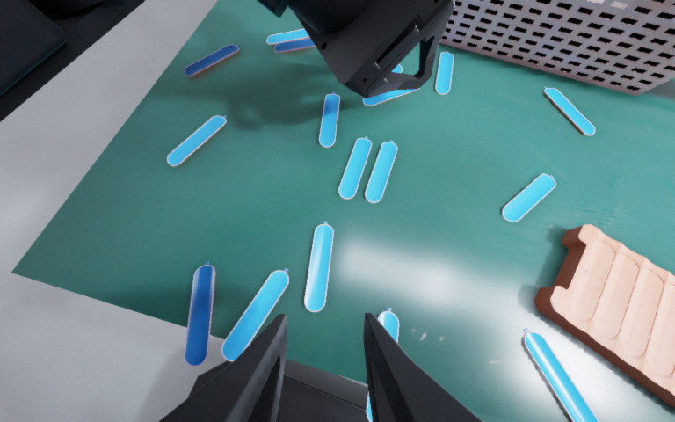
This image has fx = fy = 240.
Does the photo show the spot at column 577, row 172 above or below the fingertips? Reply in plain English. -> The spot at column 577, row 172 appears above the fingertips in the photo.
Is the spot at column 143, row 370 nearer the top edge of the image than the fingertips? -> No.
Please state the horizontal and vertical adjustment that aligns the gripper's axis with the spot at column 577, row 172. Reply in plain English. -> 213 millimeters to the right and 38 millimeters up, then it's aligned.
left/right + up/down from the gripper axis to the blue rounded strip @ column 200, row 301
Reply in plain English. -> The in-plane displacement from the gripper axis to the blue rounded strip @ column 200, row 301 amounts to 85 millimeters to the left and 33 millimeters down.
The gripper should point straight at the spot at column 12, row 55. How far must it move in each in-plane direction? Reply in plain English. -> 91 millimeters to the left and 98 millimeters up.
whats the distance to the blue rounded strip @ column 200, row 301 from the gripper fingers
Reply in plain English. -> Distance is 106 millimeters.
